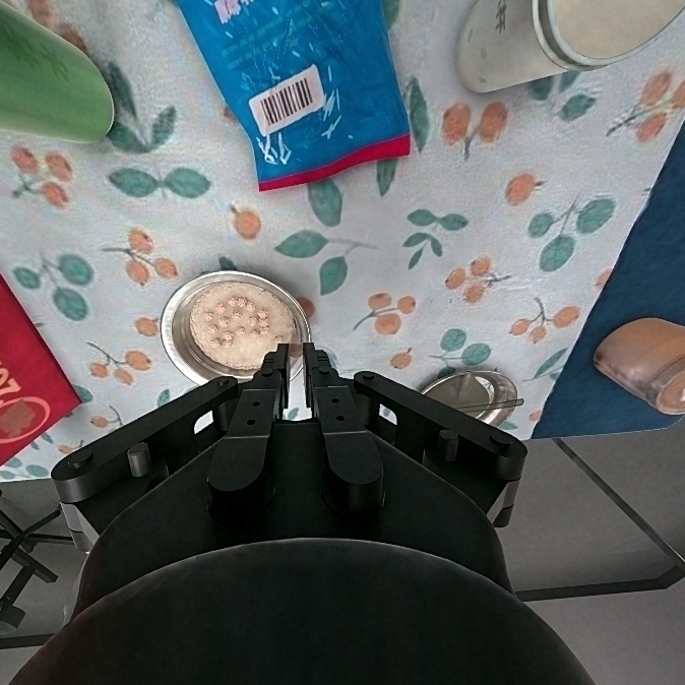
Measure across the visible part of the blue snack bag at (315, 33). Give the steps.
True span ≈ 11.3 cm
Edges: (205, 61), (385, 16)
Apparent span = √((385 − 205)² + (61 − 16)²) = 186 px
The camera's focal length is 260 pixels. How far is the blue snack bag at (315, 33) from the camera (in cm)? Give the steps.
Depth = focal length × true span ÷ apparent span = 260 × 11.3 ÷ 186 = 15.8 cm
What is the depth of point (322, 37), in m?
0.151
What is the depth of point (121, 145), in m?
0.194
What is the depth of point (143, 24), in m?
0.165
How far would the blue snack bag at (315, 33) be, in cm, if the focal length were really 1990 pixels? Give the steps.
Depth = focal length × true span ÷ apparent span = 1990 × 11.3 ÷ 186 = 120.9 cm
